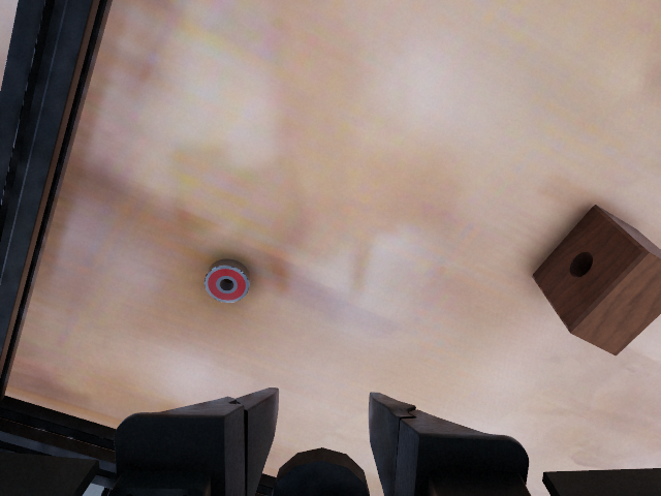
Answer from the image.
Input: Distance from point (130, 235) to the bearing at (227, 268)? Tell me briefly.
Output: Close to 4.2 centimetres.
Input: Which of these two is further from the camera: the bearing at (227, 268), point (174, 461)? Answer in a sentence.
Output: It would be the bearing at (227, 268).
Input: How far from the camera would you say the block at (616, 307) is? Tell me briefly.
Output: 19.1 centimetres from the camera.
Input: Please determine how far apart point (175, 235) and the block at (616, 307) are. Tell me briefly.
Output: Best guess: 17.3 centimetres.
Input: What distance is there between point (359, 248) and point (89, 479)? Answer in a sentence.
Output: The distance is about 13.3 centimetres.
